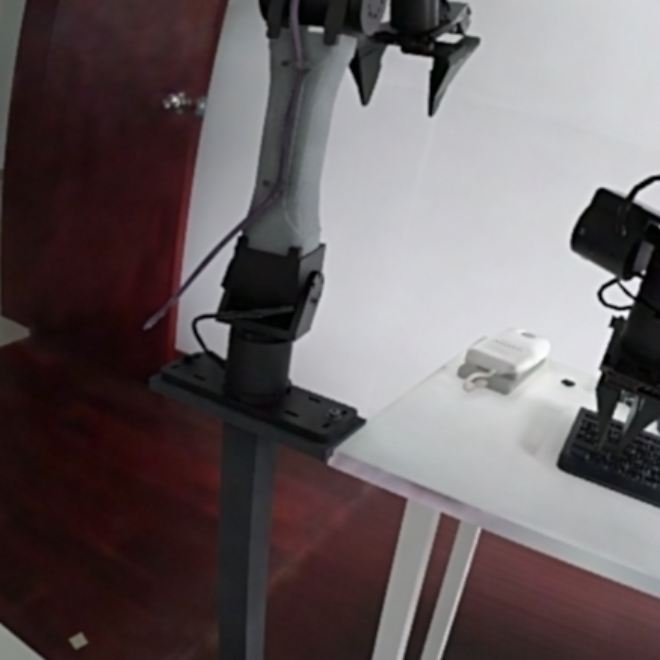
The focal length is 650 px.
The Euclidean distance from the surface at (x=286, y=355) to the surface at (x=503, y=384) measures 28.5 cm.
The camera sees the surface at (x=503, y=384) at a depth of 74.2 cm.
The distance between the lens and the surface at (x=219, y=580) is 70.0 cm.
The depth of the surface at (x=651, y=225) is 50.8 cm.
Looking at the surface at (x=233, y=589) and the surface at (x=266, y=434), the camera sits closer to the surface at (x=266, y=434).
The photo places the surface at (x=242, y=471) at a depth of 63.7 cm.
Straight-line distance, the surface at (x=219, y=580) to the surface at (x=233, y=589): 2.0 cm.
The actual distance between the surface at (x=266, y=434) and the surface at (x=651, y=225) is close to 38.8 cm.
